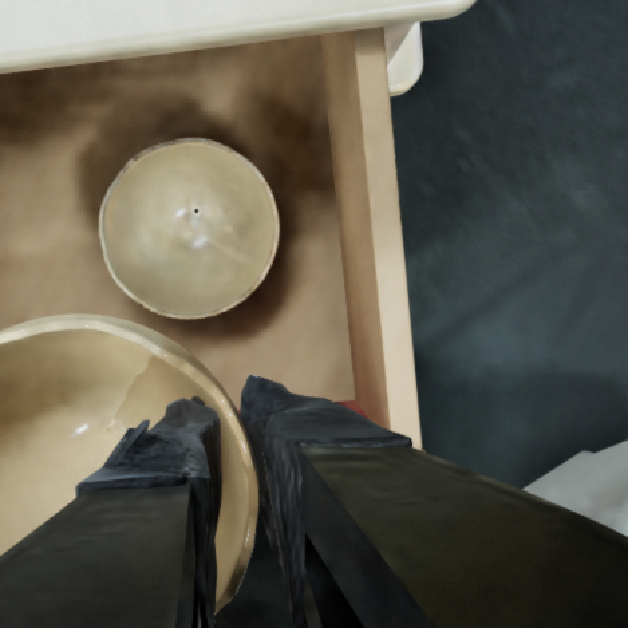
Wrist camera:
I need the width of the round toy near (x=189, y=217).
About 1.7 inches.

